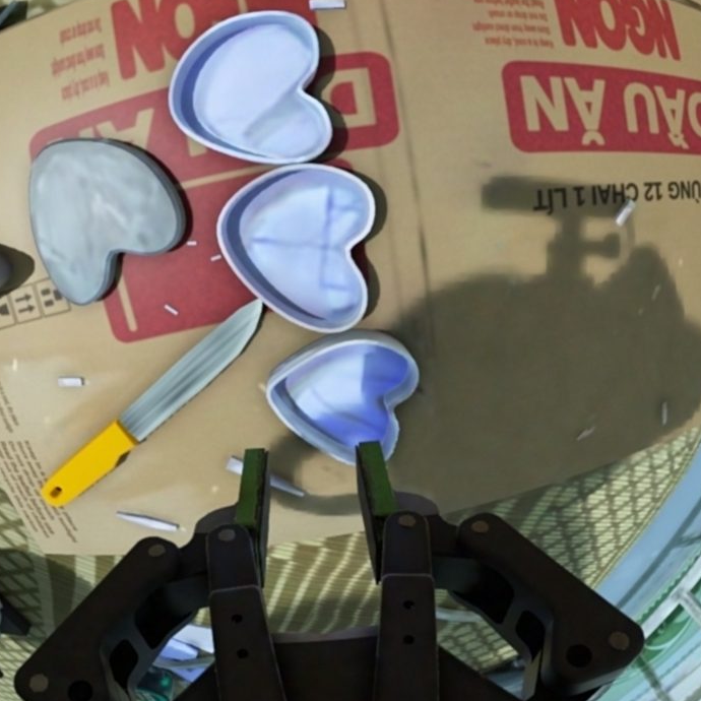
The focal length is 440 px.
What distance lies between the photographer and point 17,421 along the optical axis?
9.48 inches

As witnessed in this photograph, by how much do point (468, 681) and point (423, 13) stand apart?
0.27 metres

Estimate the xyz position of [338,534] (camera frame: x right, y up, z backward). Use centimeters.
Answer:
(-0.7, -13.5, -30.5)

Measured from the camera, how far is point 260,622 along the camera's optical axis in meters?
0.08

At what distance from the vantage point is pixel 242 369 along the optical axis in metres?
0.25

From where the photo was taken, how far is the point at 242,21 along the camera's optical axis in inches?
6.52

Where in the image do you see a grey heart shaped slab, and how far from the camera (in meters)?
(85,194), 0.189 meters

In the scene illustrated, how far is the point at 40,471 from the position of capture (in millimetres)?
258

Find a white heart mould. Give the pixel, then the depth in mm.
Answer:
(232,115), 191 mm

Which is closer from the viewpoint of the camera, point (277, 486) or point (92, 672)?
point (92, 672)

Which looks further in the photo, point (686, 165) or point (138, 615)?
point (686, 165)

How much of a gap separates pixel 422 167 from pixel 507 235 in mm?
64

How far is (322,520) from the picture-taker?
0.30 m

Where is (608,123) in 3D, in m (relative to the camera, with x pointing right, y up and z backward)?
(0.164, 0.138, -0.218)

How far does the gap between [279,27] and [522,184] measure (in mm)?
157

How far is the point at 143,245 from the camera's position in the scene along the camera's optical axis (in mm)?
204

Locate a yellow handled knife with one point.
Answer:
(213, 354)

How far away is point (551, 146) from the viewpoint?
0.724 ft

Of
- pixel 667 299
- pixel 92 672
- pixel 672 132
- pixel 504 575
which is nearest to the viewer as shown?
pixel 92 672

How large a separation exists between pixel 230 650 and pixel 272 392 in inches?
6.91
